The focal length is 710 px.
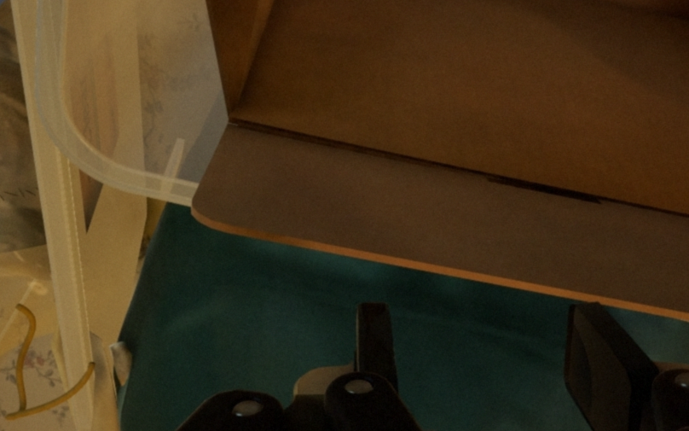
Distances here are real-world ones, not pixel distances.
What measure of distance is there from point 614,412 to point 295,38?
0.249 metres

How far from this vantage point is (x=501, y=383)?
334 millimetres

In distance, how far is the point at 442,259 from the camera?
21.4cm

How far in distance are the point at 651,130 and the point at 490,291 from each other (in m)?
0.114

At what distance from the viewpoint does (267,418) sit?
0.365ft

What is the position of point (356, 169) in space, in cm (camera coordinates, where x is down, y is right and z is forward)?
(-1.8, 0.4, 27.3)

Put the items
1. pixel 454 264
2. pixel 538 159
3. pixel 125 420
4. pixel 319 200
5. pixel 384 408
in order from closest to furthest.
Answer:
pixel 384 408 → pixel 454 264 → pixel 319 200 → pixel 538 159 → pixel 125 420

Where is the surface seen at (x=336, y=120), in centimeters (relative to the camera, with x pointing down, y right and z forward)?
(-4.0, -0.3, 30.2)

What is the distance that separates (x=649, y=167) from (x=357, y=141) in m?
0.140

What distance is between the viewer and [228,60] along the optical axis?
0.946ft

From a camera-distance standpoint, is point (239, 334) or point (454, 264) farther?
point (239, 334)

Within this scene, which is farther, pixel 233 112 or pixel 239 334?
pixel 239 334

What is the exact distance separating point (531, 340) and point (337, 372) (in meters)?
0.237

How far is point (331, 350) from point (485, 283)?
93mm

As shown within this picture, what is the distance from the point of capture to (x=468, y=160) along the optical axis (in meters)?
0.302

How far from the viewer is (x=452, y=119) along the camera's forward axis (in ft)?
1.056

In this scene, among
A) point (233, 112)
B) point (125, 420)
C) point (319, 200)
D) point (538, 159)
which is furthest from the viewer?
point (125, 420)

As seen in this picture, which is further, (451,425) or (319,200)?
(451,425)

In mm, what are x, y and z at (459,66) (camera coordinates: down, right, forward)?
(-74, 57, 356)

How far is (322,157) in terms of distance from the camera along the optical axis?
0.911 feet

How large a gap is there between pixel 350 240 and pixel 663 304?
0.098 m

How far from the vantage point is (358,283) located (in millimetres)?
352

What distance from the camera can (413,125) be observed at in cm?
31.1
